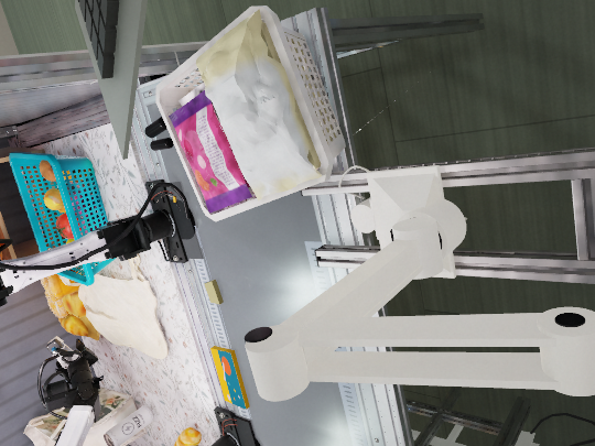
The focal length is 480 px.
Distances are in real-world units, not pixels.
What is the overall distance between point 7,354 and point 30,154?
0.764 metres

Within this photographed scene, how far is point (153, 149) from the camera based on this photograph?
1.029m

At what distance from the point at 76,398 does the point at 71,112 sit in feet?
2.516

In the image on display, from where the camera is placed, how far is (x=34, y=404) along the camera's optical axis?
165.8 cm

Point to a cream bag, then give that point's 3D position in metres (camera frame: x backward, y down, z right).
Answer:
[129,324], at (-1.374, 0.285, -0.472)

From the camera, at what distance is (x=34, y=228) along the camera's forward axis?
1375 mm

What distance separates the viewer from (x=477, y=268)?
2.103ft

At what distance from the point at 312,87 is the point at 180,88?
0.269 m

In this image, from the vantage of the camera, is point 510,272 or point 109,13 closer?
point 109,13

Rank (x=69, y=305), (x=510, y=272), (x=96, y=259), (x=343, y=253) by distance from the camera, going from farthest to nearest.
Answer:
(x=69, y=305) > (x=96, y=259) > (x=343, y=253) > (x=510, y=272)

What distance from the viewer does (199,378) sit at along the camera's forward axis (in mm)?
1285

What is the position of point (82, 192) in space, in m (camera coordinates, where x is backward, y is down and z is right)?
(-1.230, -0.078, -0.540)

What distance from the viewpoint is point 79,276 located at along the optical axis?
1.309m

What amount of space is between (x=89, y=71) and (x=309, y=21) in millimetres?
335

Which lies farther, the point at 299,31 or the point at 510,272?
the point at 299,31

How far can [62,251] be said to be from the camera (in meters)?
0.978

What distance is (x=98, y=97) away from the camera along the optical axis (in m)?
1.210

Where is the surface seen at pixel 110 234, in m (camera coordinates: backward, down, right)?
(-1.022, 0.023, -0.390)
